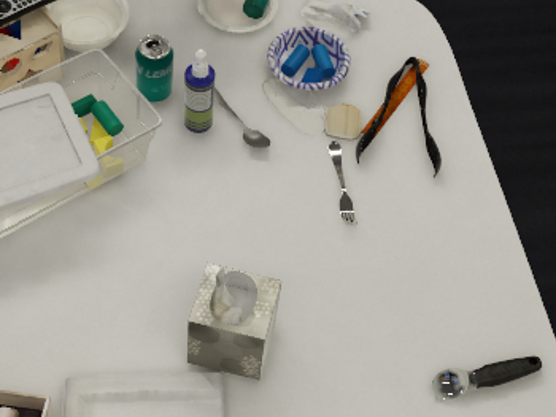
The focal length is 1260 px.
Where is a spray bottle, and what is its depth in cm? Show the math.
Location: (194, 89)
Edges: (184, 99), (214, 99)
Apparent size = 214 - 184 = 30 px
Real size ≈ 5.0 cm
Depth = focal length * real size / apparent size = 1260 * 5.0 / 30 = 210.0 cm
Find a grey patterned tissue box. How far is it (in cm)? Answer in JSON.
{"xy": [221, 305], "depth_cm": 182.3}
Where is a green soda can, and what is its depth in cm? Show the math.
Location: (154, 84)
Edges: (135, 68), (173, 68)
Apparent size = 173 - 135 = 38 px
Real size ≈ 6.4 cm
Depth = focal length * real size / apparent size = 1260 * 6.4 / 38 = 212.2 cm
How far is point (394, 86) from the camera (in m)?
2.326
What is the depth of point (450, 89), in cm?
234.9
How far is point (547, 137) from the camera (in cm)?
328.4
